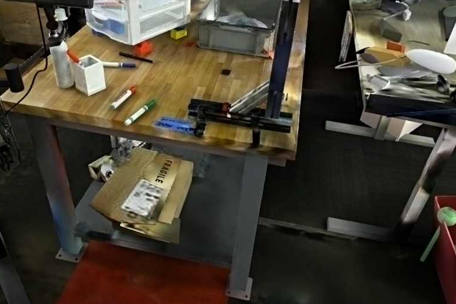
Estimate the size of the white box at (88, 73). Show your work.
Physical size ≈ 12.1 cm
Endpoints: (85, 56), (92, 94)
Size in pixels = √((92 - 85)² + (94 - 56)²) = 39 px
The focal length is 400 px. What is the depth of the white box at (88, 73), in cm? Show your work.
Depth = focal length · physical size / size in pixels = 400 · 12.1 / 39 = 124.1 cm
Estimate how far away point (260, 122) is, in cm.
116.4
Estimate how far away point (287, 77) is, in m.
1.415
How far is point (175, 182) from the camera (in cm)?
163.7
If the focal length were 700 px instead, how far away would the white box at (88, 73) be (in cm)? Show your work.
Depth = focal length · physical size / size in pixels = 700 · 12.1 / 39 = 217.2 cm
